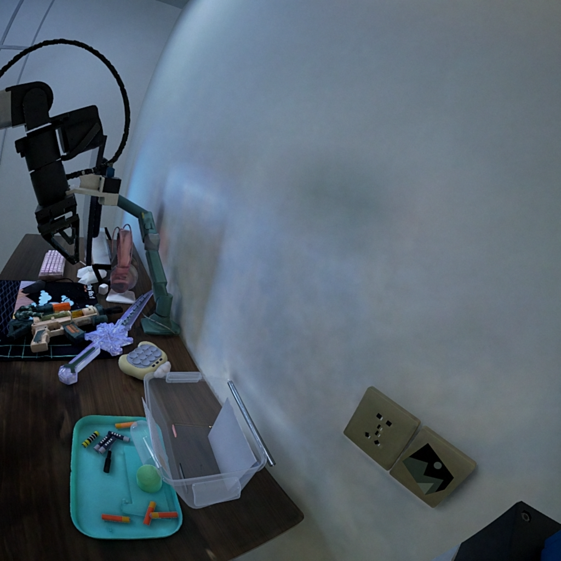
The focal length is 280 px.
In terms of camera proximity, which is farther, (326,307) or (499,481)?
(326,307)

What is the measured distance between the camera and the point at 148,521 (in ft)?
0.879

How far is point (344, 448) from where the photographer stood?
1.145 ft

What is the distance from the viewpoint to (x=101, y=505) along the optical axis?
0.864 ft

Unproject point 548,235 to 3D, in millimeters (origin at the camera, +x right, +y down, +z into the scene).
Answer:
(254, -43, 177)

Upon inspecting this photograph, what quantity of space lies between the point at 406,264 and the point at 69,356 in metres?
0.707

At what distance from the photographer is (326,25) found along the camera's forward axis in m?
0.383

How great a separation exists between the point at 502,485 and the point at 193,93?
4.297 feet

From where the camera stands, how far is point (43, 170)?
27.2 centimetres

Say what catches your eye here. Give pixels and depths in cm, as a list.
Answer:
- black computer monitor (90, 223): 62.6 cm
- toy gun (62, 325): 56.3 cm
- clear plastic storage box (170, 394): 45.9 cm
- beige wall socket (420, 470): 25.1 cm

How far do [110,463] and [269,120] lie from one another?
70.1 cm

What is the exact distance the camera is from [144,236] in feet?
2.640

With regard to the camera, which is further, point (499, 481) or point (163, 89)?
point (163, 89)

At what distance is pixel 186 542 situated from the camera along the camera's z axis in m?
0.267

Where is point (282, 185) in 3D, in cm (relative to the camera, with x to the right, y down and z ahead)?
(0.4, -16.3, 46.7)

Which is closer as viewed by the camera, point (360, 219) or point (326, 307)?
point (360, 219)

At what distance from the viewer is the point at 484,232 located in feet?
0.756

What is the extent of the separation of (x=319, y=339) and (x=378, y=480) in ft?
0.739
